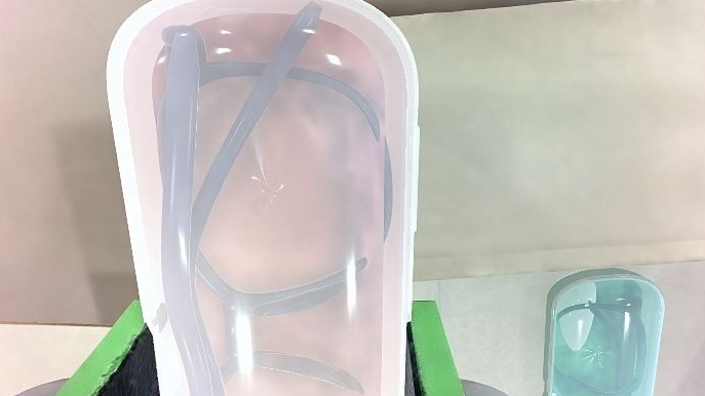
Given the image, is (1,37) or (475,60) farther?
(1,37)

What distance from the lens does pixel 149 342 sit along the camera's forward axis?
10.7 centimetres

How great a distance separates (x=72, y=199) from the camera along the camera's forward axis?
278 millimetres

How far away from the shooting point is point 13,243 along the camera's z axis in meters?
0.286

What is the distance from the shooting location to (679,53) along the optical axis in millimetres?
218

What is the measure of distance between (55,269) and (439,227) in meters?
0.237

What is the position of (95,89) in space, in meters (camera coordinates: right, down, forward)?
(-0.136, -0.058, 0.259)

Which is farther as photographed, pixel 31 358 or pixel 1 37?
pixel 1 37

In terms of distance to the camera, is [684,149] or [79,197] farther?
[79,197]

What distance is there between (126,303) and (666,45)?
320 millimetres

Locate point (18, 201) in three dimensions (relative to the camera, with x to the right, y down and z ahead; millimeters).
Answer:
(-190, 2, 278)

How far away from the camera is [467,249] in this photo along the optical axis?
0.185m

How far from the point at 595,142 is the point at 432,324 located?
0.135 meters

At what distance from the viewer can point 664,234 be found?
0.184m

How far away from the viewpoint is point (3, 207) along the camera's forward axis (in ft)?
0.917

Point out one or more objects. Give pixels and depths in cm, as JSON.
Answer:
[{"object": "pink glasses case", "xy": [257, 162], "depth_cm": 8.2}]

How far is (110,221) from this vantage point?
283 mm

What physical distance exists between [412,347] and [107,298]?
0.844ft
